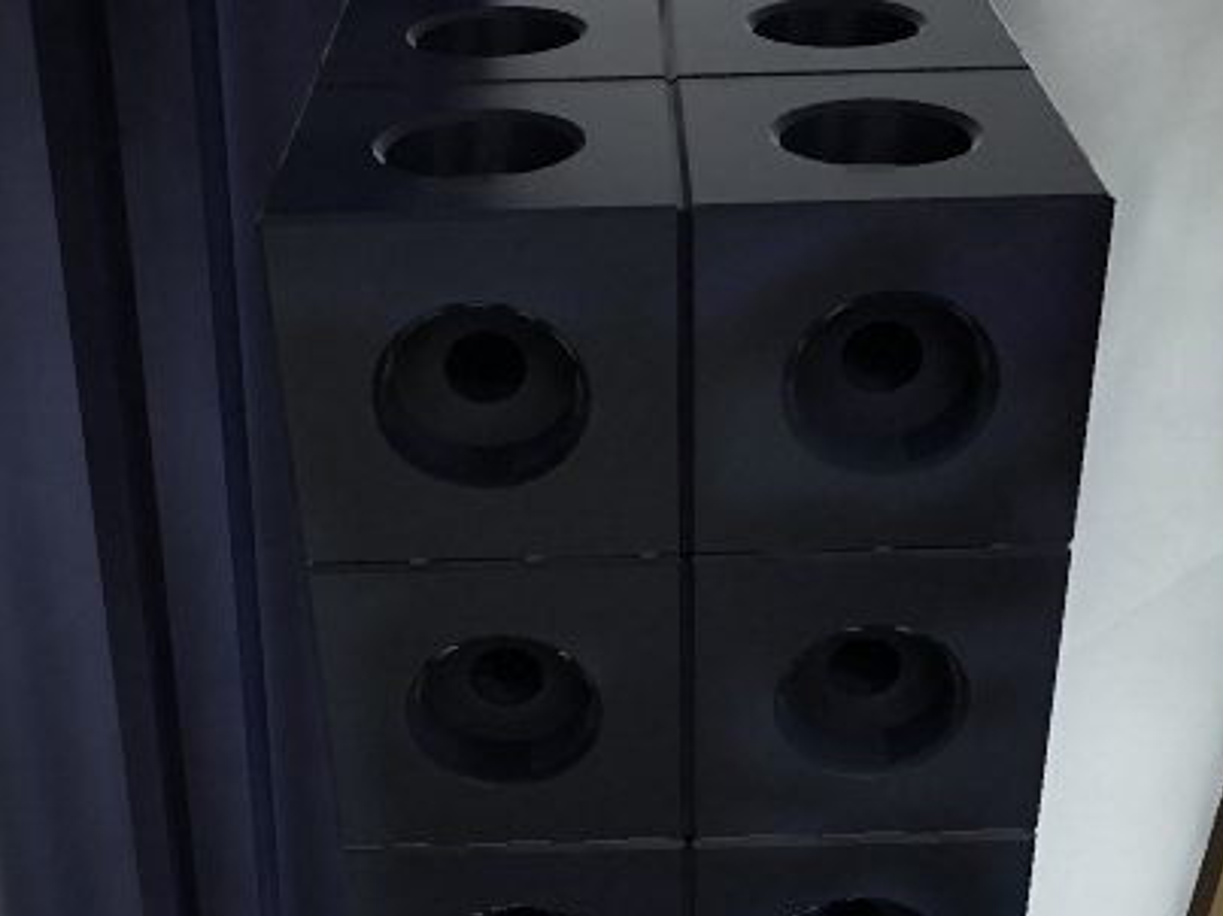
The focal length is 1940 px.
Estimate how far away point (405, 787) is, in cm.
10.7
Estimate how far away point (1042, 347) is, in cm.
9.2
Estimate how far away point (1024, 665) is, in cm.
10.3
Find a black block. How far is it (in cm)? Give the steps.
Pixel: (787, 602)
Edge pixels: (298, 539), (1070, 539)
Apparent size = 1070 - 298 = 772 px
Physical size ≈ 3.9 cm
Depth = focal length × physical size / apparent size = 1940 × 3.9 / 772 = 9.8 cm
